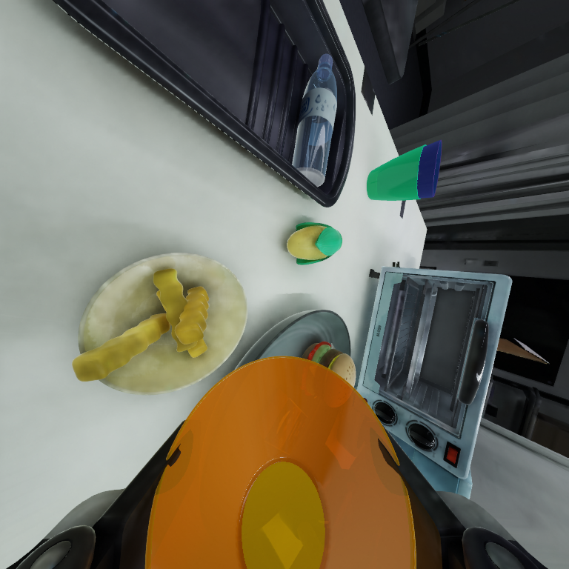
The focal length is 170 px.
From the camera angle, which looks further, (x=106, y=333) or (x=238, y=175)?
(x=238, y=175)

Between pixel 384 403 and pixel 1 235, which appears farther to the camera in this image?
pixel 384 403

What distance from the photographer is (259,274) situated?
7.04 inches

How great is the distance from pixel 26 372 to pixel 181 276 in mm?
84

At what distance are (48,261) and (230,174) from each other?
12.4 cm

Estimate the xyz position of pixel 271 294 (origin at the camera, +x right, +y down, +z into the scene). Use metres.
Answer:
(-0.015, 0.011, 0.195)

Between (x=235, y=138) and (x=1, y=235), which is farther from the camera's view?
(x=235, y=138)

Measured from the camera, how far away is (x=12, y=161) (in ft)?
0.25

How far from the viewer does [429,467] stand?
0.28 meters

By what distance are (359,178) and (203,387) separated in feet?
1.24

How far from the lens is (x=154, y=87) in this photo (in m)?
0.10

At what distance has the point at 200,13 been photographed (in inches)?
4.32

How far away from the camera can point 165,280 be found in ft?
0.34

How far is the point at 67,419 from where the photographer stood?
0.10 m

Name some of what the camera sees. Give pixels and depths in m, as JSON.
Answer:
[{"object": "toy water bottle", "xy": [313, 166], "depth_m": 0.160}, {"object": "green cup", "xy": [391, 172], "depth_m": 0.280}, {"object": "toy fry", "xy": [136, 335], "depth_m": 0.087}, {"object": "blue cup", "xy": [426, 161], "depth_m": 0.246}]

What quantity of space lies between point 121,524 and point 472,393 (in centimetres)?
37.1

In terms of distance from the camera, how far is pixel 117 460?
0.12 meters

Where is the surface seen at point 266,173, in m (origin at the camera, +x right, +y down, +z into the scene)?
(-0.018, -0.108, 0.166)
